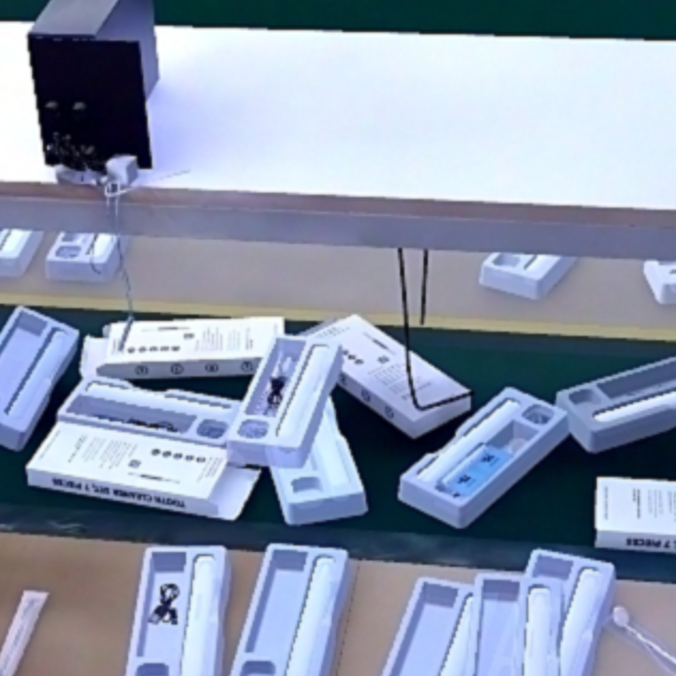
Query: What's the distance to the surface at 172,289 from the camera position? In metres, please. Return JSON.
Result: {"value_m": 2.40}
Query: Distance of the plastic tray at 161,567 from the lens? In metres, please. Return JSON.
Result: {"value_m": 1.88}
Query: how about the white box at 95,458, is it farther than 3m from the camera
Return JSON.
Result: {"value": false}
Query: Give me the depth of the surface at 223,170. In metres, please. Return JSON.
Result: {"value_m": 1.74}
